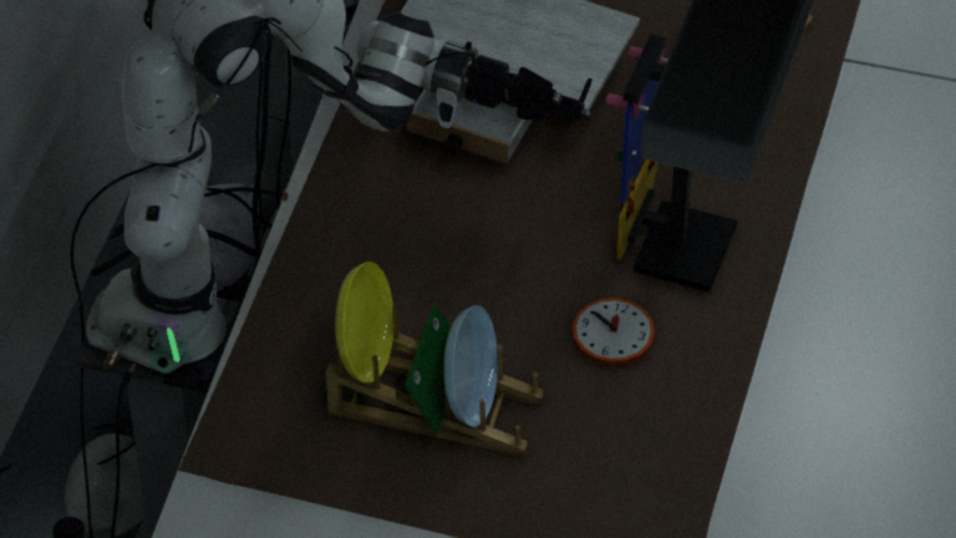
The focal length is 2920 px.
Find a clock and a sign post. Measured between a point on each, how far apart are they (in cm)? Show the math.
Clock: at (620, 324), depth ~ 459.8 cm
Sign post: at (705, 239), depth ~ 470.7 cm
Offset across the image ~ 19.5 cm
Depth offset = 470.7 - 459.8 = 10.9 cm
Distance = sqrt(offset across the image**2 + depth offset**2) = sqrt(19.5**2 + 10.9**2) = 22.3 cm
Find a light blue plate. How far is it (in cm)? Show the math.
Pixel: (469, 346)
Opposite edges: (470, 306), (470, 427)
Span in pixels = 427 - 306 = 121 px
True span ~ 18.2 cm
Depth = focal length * true span / span in pixels = 2920 * 18.2 / 121 = 439.2 cm
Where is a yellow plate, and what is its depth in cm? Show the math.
Pixel: (372, 326)
Opposite edges: (364, 263), (364, 383)
Span in pixels = 383 - 263 = 120 px
True span ~ 18.1 cm
Depth = focal length * true span / span in pixels = 2920 * 18.1 / 120 = 440.4 cm
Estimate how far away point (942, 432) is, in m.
4.482
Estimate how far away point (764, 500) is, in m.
4.398
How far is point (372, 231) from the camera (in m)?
4.740
